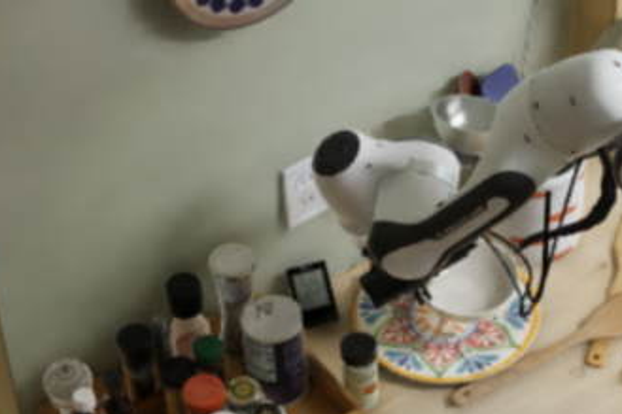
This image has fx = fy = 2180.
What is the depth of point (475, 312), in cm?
299.8
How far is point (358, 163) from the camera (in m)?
2.690
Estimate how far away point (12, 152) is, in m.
2.645
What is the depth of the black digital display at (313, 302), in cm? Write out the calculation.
Real size: about 8.7 cm
Edges: (304, 264), (319, 324)
Size in pixels = sqrt((319 - 304)^2 + (324 - 264)^2) = 62 px
Distance = focal length * real size / size in pixels = 2180 * 8.7 / 62 = 305.9 cm
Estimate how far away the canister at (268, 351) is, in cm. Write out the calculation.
Real size: about 8.4 cm
Edges: (243, 354), (305, 347)
Size in pixels = sqrt((305 - 243)^2 + (354 - 347)^2) = 62 px
Distance = focal length * real size / size in pixels = 2180 * 8.4 / 62 = 295.4 cm
